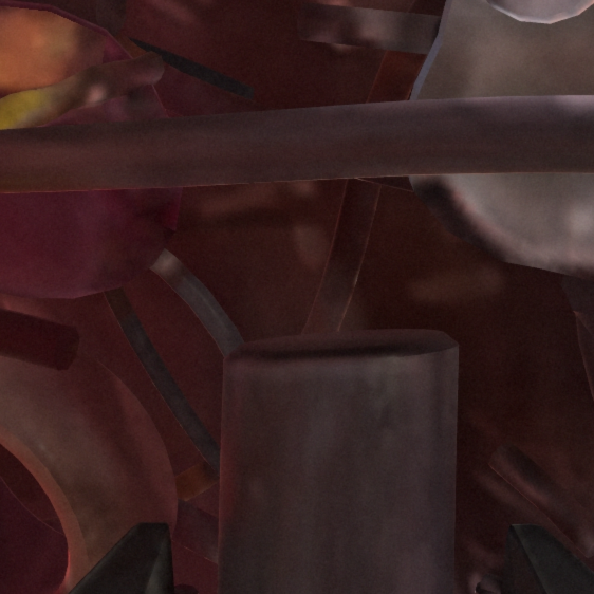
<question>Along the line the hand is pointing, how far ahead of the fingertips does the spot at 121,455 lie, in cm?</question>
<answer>1.9</answer>
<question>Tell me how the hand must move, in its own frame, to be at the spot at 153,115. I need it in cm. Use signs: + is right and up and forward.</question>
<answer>-1.6, +3.9, +1.3</answer>
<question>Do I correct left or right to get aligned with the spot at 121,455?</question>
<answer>left</answer>
